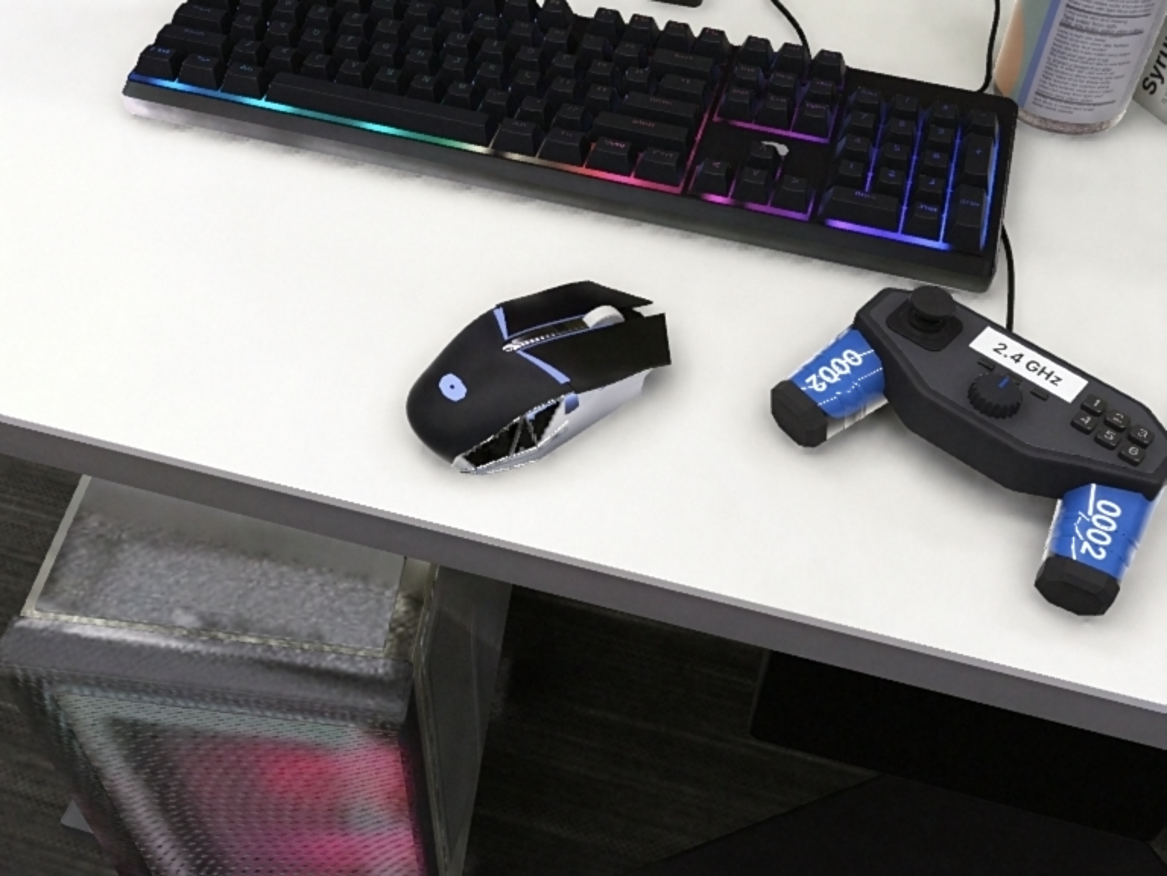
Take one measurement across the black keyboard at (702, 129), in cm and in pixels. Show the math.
Physical span ≈ 43.1 cm
Edge pixels: (173, 16), (1007, 194)
Span in the image = √((1007 − 173)² + (194 − 16)²) = 853 px
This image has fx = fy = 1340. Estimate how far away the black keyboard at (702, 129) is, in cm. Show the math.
Depth = focal length × physical span ÷ span in the image = 1340 × 43.1 ÷ 853 = 67.7 cm
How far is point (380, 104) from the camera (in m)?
0.655
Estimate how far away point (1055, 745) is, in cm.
113.3
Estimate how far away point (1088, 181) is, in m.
0.682
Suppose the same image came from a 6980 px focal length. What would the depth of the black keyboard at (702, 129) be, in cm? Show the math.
Depth = focal length × physical span ÷ span in the image = 6980 × 43.1 ÷ 853 = 352.7 cm
